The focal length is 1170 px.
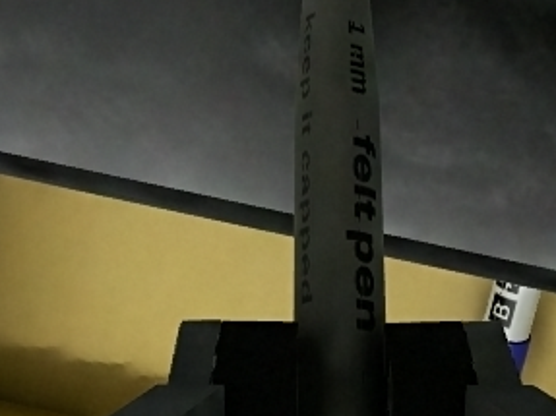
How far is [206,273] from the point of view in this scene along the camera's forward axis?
15.89 inches

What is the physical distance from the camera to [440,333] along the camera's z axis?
0.14m

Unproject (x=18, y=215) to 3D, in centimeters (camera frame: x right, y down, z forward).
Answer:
(-8.9, 0.3, 40.4)

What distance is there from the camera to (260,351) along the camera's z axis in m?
0.14

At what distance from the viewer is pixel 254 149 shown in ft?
0.74

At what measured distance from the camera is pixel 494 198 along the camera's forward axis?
0.22 metres

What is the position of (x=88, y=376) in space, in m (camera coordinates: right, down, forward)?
(-0.068, 0.060, 0.423)

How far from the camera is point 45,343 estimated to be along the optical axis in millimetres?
420

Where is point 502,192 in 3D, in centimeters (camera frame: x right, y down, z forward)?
(4.3, -0.3, 22.2)

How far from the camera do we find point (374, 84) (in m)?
0.16

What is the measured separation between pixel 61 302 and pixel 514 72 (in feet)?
0.79

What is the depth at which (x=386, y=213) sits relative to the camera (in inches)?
8.89

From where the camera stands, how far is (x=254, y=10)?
8.47 inches

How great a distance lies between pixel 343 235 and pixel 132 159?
0.285 feet

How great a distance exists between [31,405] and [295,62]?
252mm
